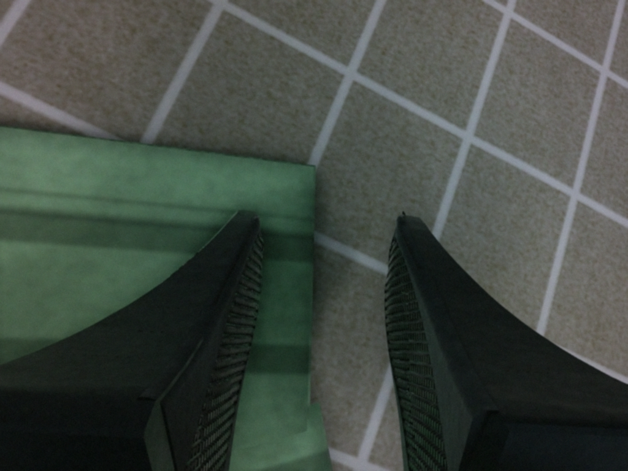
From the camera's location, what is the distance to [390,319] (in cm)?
11.1

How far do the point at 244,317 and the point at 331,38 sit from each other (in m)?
0.086

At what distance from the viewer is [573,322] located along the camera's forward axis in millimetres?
155

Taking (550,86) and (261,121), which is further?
(550,86)

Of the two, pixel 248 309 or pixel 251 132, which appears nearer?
pixel 248 309

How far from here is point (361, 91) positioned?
149mm

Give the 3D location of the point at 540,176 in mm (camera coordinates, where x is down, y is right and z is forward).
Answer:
(-18, 68, 161)

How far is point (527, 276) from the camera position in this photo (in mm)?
154

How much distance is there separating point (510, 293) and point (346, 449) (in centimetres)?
6.3

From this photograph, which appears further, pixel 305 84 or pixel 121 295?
pixel 305 84

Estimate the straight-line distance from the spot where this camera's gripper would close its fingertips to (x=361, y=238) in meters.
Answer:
0.020

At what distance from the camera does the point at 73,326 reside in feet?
0.364

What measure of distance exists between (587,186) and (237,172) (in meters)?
0.110

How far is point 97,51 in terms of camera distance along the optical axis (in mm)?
129

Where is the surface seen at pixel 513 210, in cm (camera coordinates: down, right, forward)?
(-0.7, 5.8, 15.6)

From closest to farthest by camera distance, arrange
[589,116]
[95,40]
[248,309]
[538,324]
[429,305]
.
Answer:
[429,305] → [248,309] → [95,40] → [538,324] → [589,116]

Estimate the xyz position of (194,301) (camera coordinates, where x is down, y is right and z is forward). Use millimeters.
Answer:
(10, -18, 81)

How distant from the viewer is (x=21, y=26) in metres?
0.125

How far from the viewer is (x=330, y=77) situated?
147 mm

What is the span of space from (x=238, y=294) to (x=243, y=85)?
0.217 ft

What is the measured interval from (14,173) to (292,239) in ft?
0.203

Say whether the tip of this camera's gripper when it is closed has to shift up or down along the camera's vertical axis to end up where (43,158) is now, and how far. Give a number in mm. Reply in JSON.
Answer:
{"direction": "up", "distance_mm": 19}

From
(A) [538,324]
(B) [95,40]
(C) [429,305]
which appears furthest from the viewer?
(A) [538,324]

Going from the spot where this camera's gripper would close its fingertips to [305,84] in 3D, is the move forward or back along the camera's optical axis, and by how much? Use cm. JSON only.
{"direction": "forward", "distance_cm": 2.0}

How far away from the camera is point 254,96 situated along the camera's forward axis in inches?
5.46

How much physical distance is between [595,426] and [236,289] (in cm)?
5.7

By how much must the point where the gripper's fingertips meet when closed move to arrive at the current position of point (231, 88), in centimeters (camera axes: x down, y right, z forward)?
(-4.0, -2.4, 1.4)
